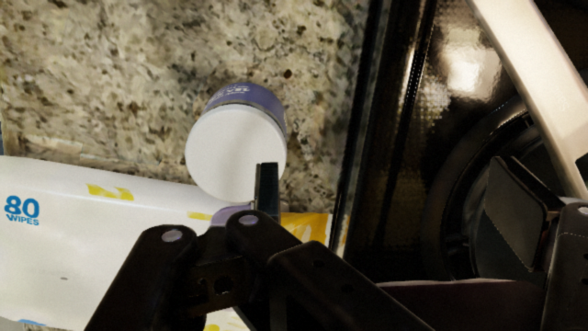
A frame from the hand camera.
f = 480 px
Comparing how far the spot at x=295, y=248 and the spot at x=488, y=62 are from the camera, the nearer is the spot at x=295, y=248.
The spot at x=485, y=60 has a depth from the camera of 0.31 m.
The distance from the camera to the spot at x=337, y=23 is 0.36 m.
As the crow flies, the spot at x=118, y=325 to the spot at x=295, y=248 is 0.04 m.
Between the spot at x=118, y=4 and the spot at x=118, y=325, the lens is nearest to the spot at x=118, y=325.
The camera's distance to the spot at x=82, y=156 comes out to 0.40 m.
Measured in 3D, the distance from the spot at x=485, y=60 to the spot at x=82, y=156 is 0.32 m.
